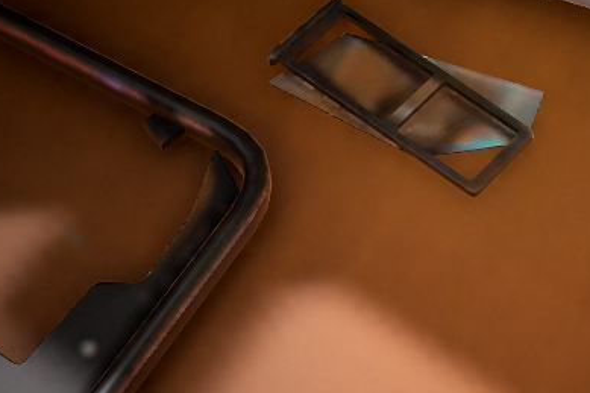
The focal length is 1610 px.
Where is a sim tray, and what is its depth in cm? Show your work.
Location: (381, 88)
Edges: (297, 27), (520, 151)
Apparent size = sqrt((520 - 297)**2 + (151 - 27)**2) = 255 px
True size ~ 4.1 cm
Distance = focal length * true size / apparent size = 1610 * 4.1 / 255 = 25.9 cm
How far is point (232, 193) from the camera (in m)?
0.236
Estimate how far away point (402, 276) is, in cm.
23.3
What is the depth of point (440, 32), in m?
0.259
